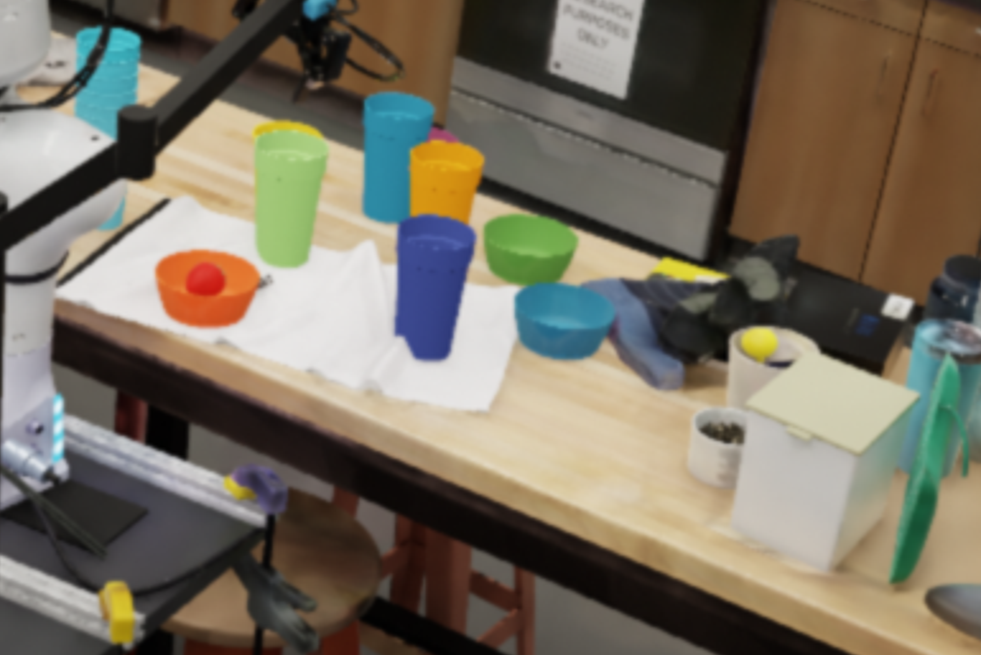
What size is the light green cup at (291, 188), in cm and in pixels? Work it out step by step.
Actual span ≈ 16.7 cm
Edge pixels: (291, 130), (291, 267)
Span in the image = 267 - 130 = 137 px
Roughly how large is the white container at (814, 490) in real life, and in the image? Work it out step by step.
Actual span ≈ 20.9 cm
Edge pixels: (777, 550), (850, 366)
Span in the image = √((850 - 777)² + (550 - 366)²) = 198 px
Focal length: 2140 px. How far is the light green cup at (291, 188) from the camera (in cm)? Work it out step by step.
Distance = focal length · actual span / span in the image = 2140 · 16.7 / 137 = 260.9 cm
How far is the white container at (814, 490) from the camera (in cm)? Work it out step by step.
Distance = focal length · actual span / span in the image = 2140 · 20.9 / 198 = 225.9 cm
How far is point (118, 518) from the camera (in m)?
2.157
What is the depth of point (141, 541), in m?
2.134
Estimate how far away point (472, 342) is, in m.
2.485
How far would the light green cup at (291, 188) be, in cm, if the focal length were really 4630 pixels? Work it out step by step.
Distance = focal length · actual span / span in the image = 4630 · 16.7 / 137 = 564.4 cm
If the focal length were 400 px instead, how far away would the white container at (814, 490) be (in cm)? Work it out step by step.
Distance = focal length · actual span / span in the image = 400 · 20.9 / 198 = 42.2 cm
